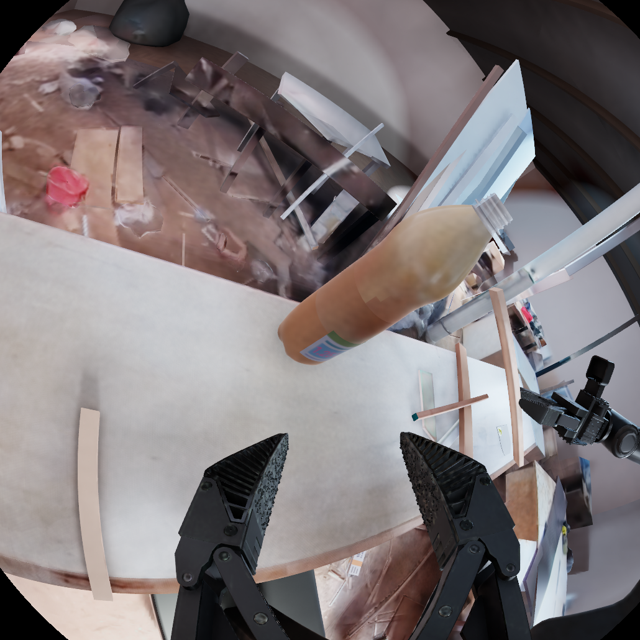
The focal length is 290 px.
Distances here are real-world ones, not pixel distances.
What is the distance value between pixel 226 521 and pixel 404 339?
21.91 inches

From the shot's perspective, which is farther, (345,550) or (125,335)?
(345,550)

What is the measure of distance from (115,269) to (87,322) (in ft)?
0.246

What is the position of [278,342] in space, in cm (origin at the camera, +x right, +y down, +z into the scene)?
(-5.7, 3.1, 38.9)

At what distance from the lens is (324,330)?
1.007 ft

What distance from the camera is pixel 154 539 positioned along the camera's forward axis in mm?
185

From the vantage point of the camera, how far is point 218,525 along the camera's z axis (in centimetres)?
7.9

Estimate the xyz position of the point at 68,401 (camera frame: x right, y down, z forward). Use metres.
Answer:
(-0.244, 0.077, 0.194)

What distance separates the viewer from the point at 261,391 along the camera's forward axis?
34.1 centimetres

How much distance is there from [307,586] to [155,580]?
884 mm

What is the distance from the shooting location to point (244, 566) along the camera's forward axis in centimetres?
6.5

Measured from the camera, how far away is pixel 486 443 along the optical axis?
2.129 ft

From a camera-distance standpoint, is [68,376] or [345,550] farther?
[345,550]

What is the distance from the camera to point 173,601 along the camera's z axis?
1.500 feet

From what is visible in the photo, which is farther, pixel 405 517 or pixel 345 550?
pixel 405 517

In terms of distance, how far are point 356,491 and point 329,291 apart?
0.915ft

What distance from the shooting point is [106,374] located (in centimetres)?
23.2
